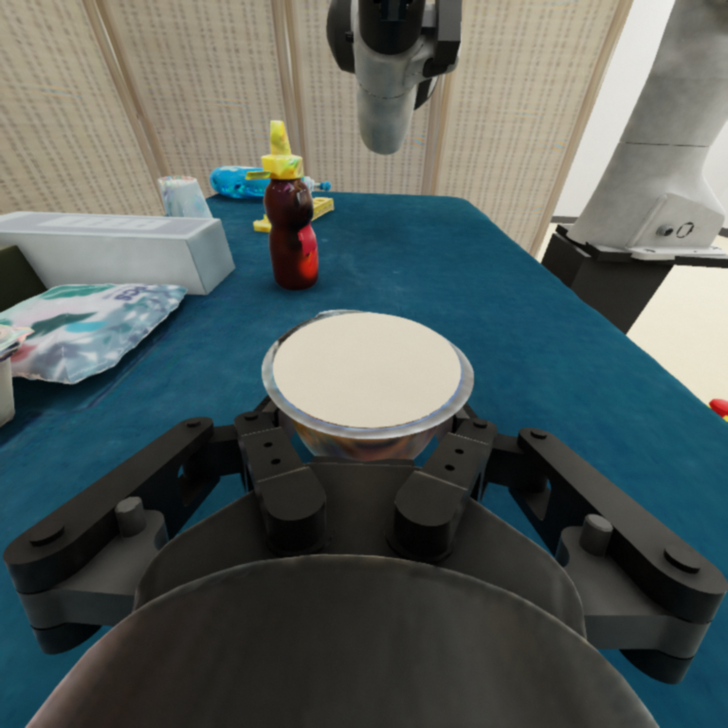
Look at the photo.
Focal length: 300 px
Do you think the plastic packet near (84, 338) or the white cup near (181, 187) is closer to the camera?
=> The plastic packet
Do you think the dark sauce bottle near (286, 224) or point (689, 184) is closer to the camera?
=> The dark sauce bottle near (286, 224)
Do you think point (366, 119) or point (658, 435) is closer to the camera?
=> Point (658, 435)
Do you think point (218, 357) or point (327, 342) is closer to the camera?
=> Point (327, 342)
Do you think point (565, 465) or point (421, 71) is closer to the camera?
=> Point (565, 465)
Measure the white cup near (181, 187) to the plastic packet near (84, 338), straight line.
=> 0.298 m
